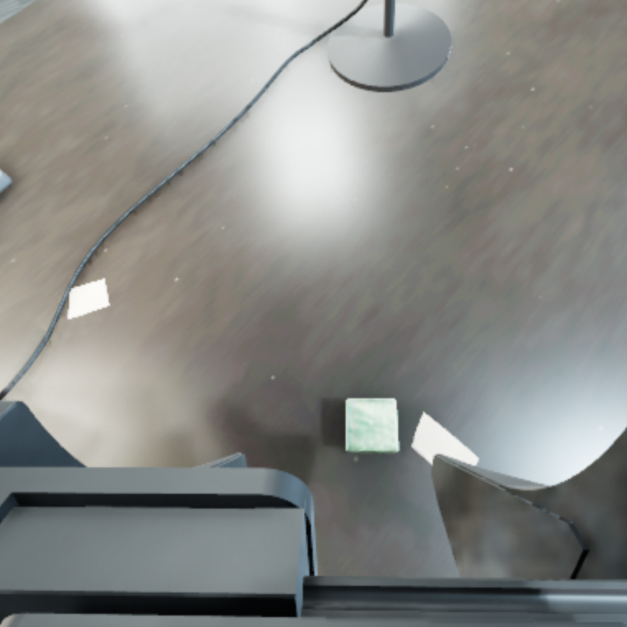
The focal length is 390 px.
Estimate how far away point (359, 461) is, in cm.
24.4
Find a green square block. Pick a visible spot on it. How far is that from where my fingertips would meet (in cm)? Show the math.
Where the fingertips would meet: pixel (338, 463), depth ≈ 15.5 cm
Green square block: pixel (380, 413), depth ≈ 22.5 cm
Forward = object depth - fingertip depth = 22.5 - 15.5 = 7.0 cm
Right of the fingertips ≈ 2.5 cm
Down from the fingertips ≈ 0.1 cm
Straight-line distance = √(forward² + right² + down²) = √(7.0² + 2.5² + 0.1²) = 7.4 cm
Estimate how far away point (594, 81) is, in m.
0.344
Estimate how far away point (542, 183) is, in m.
0.309
